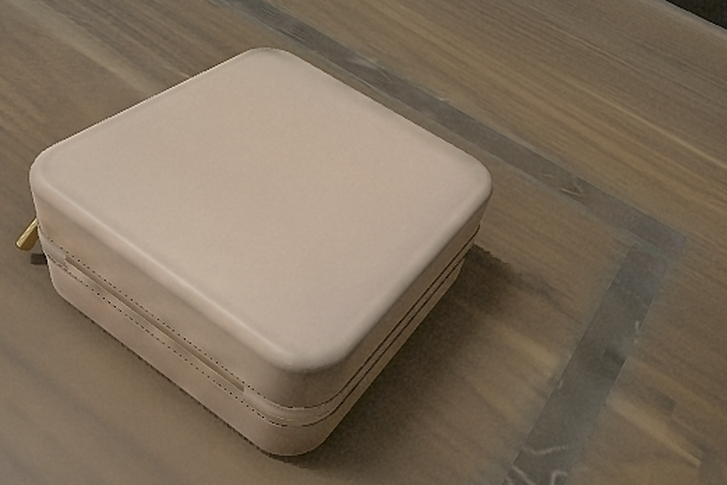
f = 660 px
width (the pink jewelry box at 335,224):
10.4 centimeters.
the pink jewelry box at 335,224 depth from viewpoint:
17.7 centimeters.
